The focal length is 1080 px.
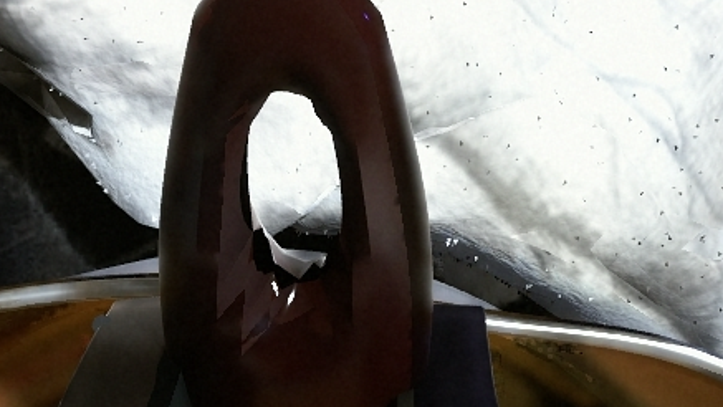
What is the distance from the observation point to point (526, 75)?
7.86 inches

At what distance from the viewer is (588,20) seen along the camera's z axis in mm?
201

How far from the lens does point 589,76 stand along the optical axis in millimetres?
198

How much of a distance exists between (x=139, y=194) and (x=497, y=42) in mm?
70

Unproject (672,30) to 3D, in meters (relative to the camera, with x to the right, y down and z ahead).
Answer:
(0.058, -0.032, 0.201)

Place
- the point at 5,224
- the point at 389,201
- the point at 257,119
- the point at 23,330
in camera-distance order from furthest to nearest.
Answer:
the point at 5,224 → the point at 23,330 → the point at 257,119 → the point at 389,201

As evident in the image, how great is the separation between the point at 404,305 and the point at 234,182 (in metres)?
0.013

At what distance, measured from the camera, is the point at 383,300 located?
6.6cm

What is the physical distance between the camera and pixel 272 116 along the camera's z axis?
0.183 m

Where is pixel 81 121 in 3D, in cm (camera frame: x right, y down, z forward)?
(-5.1, -1.5, 19.9)

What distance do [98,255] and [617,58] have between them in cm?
13.1

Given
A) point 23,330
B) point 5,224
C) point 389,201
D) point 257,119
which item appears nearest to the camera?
point 389,201

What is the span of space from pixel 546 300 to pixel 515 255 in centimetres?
2.9

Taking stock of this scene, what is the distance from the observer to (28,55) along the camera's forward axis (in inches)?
7.14

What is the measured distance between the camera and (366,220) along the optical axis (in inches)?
2.41

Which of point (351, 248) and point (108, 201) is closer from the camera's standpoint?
point (351, 248)

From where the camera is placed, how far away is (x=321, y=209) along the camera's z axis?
0.194 meters

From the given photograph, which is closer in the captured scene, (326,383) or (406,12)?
(326,383)

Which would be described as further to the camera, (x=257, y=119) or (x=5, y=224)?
(x=5, y=224)

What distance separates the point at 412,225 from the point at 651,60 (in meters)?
0.148

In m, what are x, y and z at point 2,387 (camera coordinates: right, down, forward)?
(-0.079, 0.041, 0.240)

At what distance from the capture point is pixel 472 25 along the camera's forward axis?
0.644ft

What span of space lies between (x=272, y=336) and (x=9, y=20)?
0.407ft
